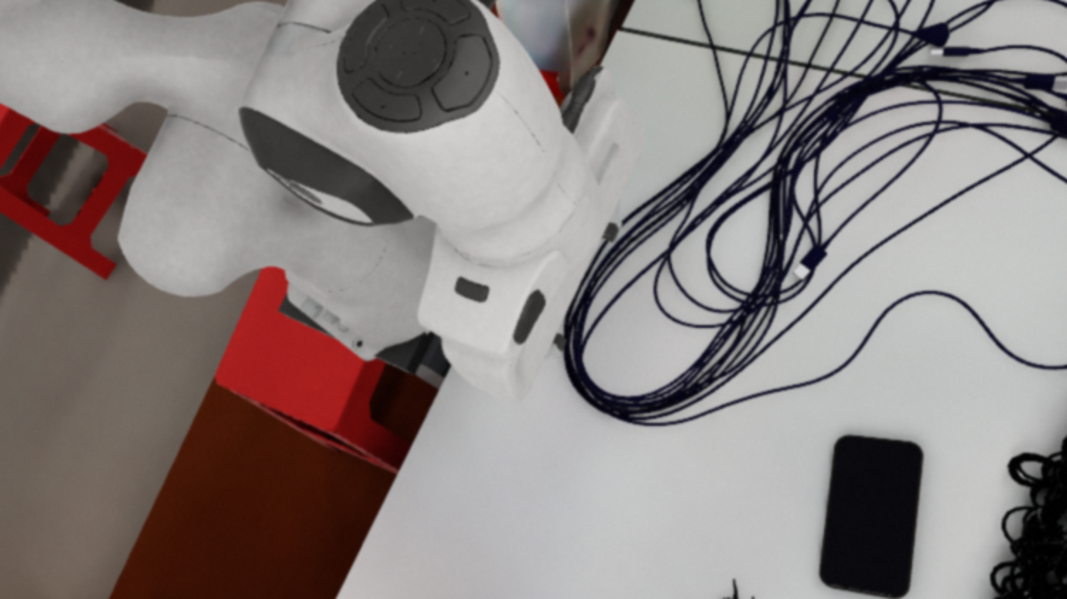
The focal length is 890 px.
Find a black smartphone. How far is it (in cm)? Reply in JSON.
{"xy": [854, 510], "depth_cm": 79.5}
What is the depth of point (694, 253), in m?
0.925
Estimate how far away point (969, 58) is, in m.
0.858
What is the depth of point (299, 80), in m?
0.430
